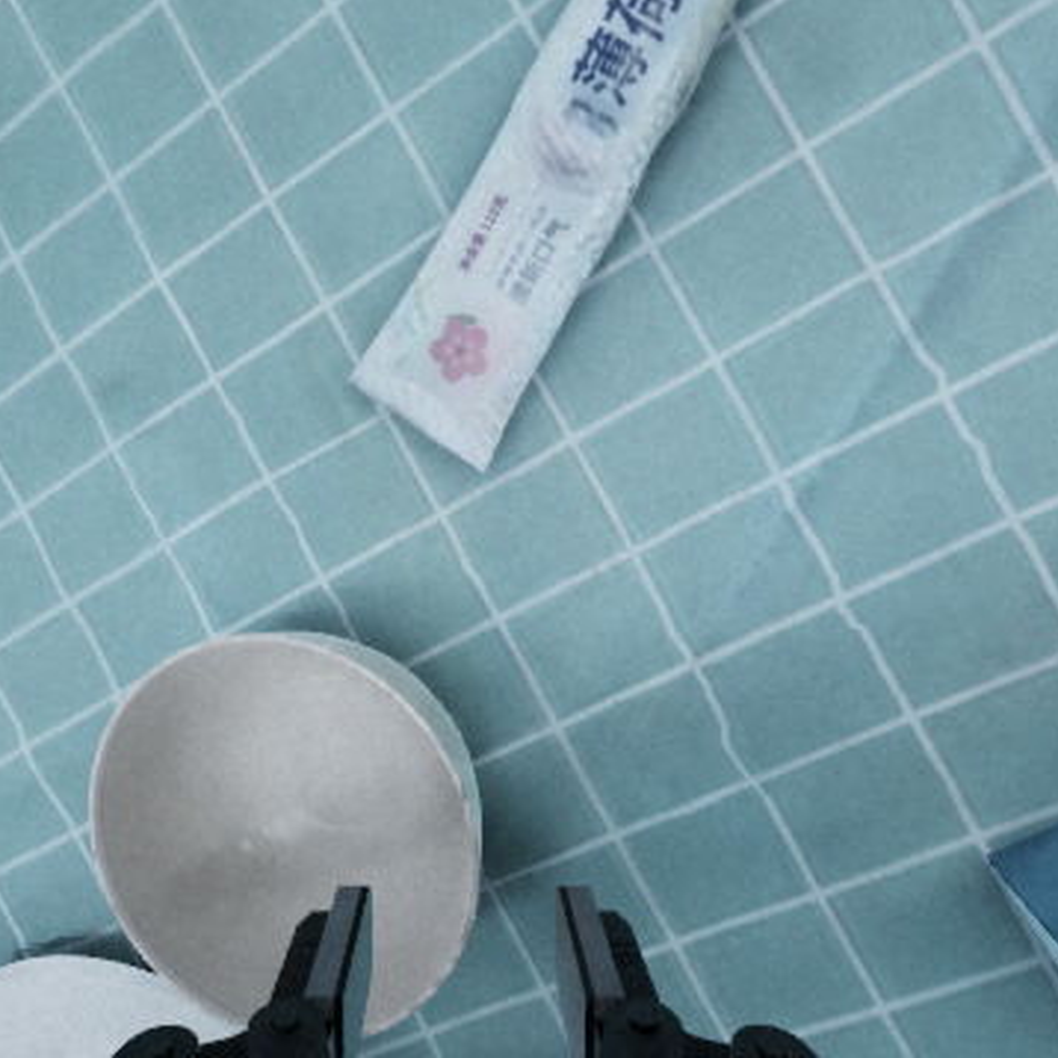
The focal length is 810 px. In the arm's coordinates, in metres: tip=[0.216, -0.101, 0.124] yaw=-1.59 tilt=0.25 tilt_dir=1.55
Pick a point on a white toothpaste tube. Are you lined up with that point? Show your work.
White toothpaste tube: at (492, 237)
Where the gripper would land: (536, 762)
Gap right in the picture ≈ -0.012 m
Gap up in the picture ≈ 0.162 m
Picture right, in the arm's axes = (cos(yaw), sin(yaw)) = (cos(-1.59), sin(-1.59)) = (-0.019, -1.000)
Picture up, in the arm's axes = (-sin(yaw), cos(yaw)) = (1.000, -0.019)
Move = gap right × picture right + gap up × picture up = -0.012 × (-0.019, -1.000) + 0.162 × (1.000, -0.019) = (0.162, 0.009) m
Goal = tip + move = (0.216, -0.101) + (0.162, 0.009) = (0.378, -0.092) m
Distance to move = √(0.162² + 0.009²) = 0.162 m
Lined up (within 0.02 m)? 0.162 ≥ 0.02, so no
